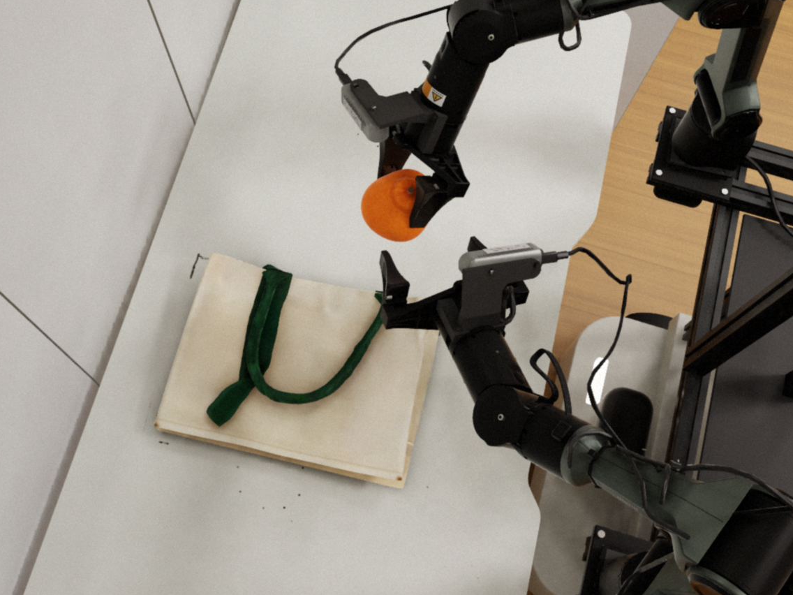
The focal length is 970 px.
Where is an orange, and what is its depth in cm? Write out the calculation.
Position in the image: (382, 197)
Edges: (391, 173), (395, 241)
Size in pixels = sqrt((395 - 391)**2 + (241 - 173)**2) = 68 px
Real size ~ 7.9 cm
Depth = focal length * real size / size in pixels = 970 * 7.9 / 68 = 112.7 cm
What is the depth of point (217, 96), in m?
1.438
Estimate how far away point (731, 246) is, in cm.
136.8
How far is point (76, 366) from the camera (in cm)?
123.5
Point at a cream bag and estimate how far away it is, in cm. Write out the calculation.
Position in the image: (294, 403)
Edges: (181, 339), (424, 398)
Size in pixels = sqrt((424 - 181)**2 + (398 - 339)**2) = 250 px
Real size ~ 32.8 cm
Depth = focal length * real size / size in pixels = 970 * 32.8 / 250 = 127.3 cm
